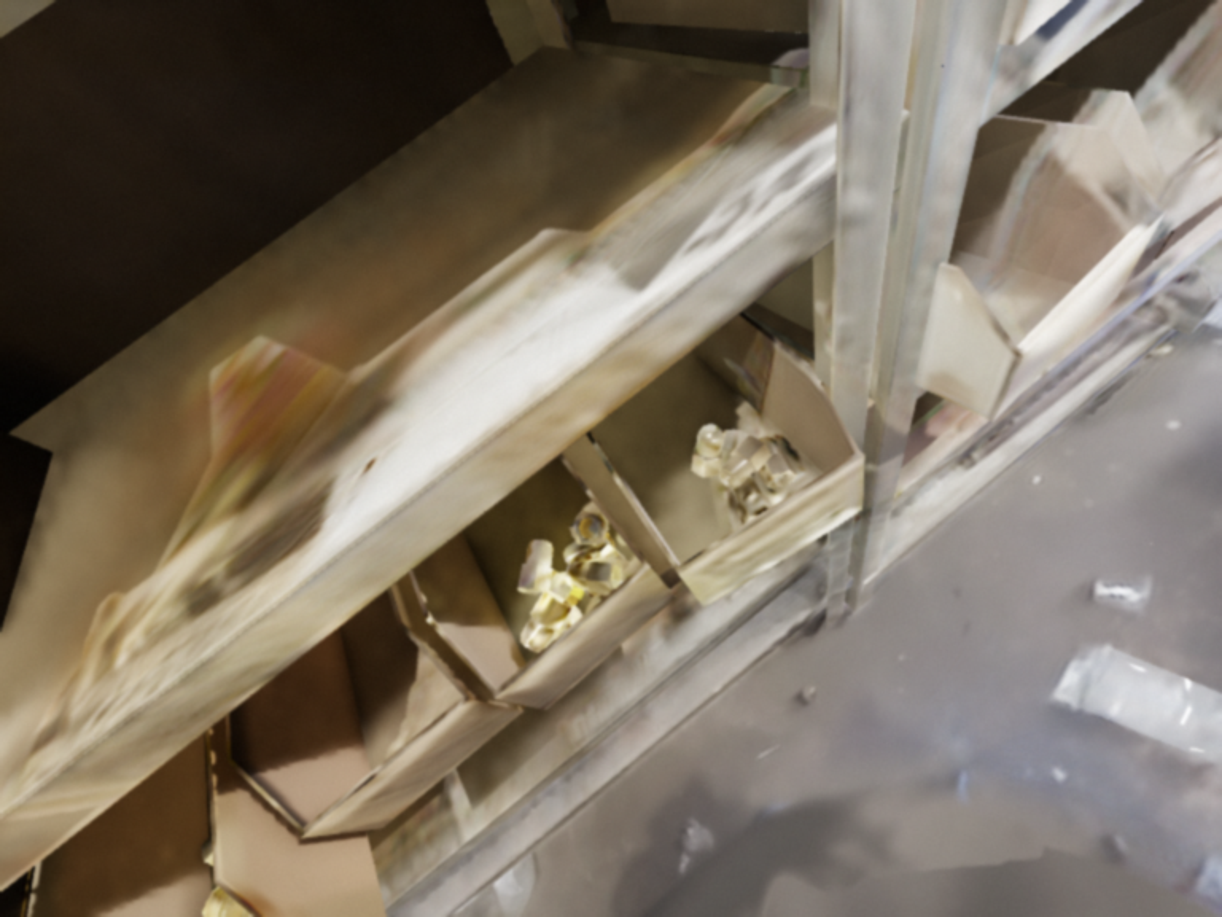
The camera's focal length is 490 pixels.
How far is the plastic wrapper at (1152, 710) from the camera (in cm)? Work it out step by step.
Real size ≈ 8.7 cm
Edge pixels: (1143, 733), (1168, 672)
Size in the image = sqrt((1168 - 1143)^2 + (733 - 672)^2) = 66 px
Depth = focal length * real size / size in the image = 490 * 8.7 / 66 = 64.6 cm
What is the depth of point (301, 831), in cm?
28.3
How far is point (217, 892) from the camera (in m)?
0.329
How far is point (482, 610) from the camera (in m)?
0.355
